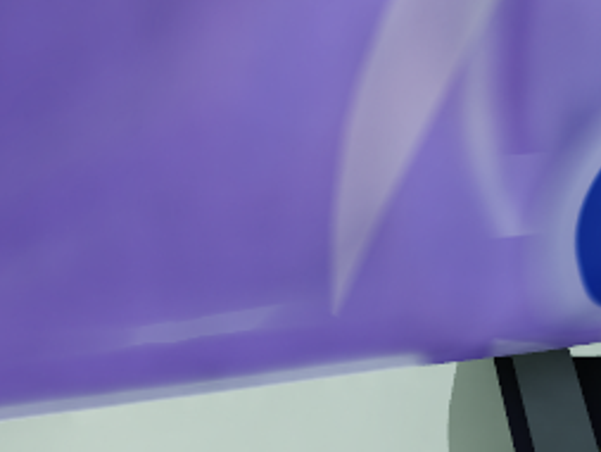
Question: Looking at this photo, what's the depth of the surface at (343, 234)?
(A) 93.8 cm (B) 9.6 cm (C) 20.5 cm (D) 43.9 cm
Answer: (B) 9.6 cm

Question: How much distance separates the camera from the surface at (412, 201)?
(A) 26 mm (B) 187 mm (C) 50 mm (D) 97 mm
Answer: (D) 97 mm

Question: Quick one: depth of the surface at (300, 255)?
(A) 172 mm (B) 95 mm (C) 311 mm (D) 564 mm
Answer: (B) 95 mm

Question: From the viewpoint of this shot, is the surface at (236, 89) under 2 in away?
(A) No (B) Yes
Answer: (A) No

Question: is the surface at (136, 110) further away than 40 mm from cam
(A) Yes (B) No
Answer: (A) Yes

